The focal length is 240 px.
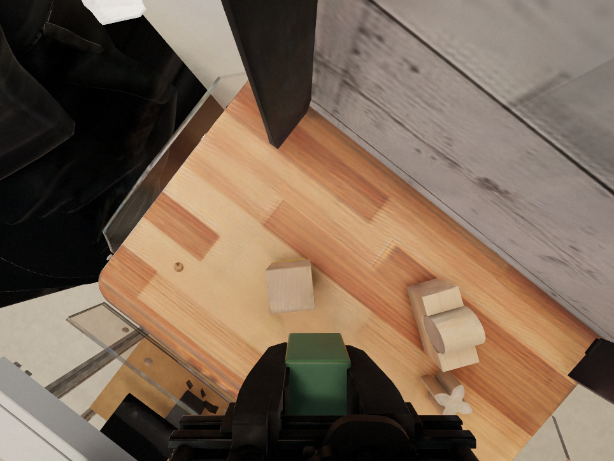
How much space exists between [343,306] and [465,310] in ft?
0.30

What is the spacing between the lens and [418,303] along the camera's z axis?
200mm

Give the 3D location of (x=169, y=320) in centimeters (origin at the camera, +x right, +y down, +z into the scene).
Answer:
(-12.4, 8.0, 21.9)

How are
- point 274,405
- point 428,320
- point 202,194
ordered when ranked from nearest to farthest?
point 274,405 → point 428,320 → point 202,194

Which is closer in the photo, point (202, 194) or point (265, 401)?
point (265, 401)

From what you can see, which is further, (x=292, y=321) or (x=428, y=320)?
(x=292, y=321)

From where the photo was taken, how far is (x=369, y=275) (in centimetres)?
21.9

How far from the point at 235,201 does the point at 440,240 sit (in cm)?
18.4

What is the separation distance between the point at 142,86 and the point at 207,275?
0.24 m

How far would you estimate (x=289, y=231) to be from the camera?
21.7cm

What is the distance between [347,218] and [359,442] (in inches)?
6.43

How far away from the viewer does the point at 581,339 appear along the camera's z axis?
0.730 ft

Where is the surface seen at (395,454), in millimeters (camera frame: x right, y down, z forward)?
(25, 64, 72)

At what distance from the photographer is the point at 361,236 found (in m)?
0.22

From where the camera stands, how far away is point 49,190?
0.22m

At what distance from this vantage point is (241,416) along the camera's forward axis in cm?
7.8

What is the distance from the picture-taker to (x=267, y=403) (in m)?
0.08
